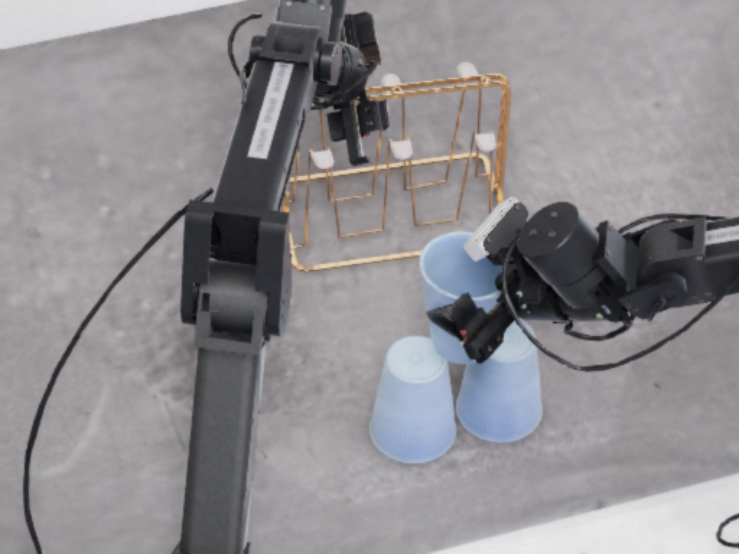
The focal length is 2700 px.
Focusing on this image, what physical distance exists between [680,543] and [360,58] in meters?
0.55

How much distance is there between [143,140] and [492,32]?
0.42 meters

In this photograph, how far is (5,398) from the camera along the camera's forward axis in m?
2.63

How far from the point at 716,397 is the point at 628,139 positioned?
0.36 metres

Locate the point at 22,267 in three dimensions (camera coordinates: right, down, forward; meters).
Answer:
(-0.354, -0.010, 2.748)

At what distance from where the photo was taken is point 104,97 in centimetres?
291.2

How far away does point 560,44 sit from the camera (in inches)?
117.39

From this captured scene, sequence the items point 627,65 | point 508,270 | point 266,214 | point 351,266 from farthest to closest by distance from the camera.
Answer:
point 627,65
point 351,266
point 508,270
point 266,214

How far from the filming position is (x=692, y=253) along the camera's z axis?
2.28 m

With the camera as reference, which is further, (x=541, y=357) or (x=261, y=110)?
(x=541, y=357)

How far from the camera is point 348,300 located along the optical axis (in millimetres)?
2727

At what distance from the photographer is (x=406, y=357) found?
2.54 m

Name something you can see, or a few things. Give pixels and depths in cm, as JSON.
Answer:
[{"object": "gold wire cup holder", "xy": [322, 159], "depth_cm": 265.7}]

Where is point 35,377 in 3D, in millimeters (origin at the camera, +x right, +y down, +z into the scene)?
(-329, 99, 2653)

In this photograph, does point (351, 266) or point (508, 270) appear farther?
point (351, 266)

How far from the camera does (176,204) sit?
2810 mm

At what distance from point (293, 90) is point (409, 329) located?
1.425 feet

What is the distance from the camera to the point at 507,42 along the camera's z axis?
2.98 meters
